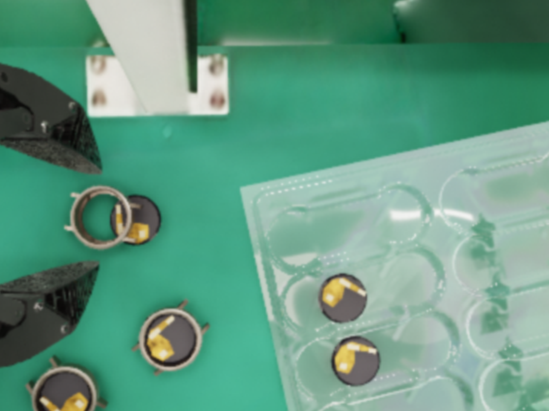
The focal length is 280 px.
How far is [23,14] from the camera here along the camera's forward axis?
0.170 metres

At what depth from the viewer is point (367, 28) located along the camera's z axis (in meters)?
0.244

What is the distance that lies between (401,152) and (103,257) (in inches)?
9.37

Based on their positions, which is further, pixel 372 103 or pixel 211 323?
pixel 372 103

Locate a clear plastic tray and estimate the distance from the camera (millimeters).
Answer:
[522, 372], 266 millimeters

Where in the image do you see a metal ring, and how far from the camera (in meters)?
[98, 188], 0.172 meters

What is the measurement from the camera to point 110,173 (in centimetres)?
18.4

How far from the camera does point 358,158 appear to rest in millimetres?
238

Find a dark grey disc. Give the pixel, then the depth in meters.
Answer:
[364,362], 0.228 meters

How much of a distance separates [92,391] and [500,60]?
39.4 centimetres

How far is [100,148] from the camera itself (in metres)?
0.182

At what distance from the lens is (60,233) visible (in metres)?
0.172

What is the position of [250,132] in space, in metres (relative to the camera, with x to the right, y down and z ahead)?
(-0.025, -0.054, 0.214)

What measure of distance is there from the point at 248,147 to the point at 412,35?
6.13 inches

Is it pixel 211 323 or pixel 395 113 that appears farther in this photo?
pixel 395 113

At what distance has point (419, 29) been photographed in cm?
25.7

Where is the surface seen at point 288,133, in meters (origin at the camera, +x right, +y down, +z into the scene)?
(0.003, -0.053, 0.223)

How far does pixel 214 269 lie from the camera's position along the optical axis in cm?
20.3

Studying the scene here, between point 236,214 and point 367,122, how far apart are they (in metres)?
0.123

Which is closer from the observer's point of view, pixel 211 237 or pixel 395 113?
pixel 211 237
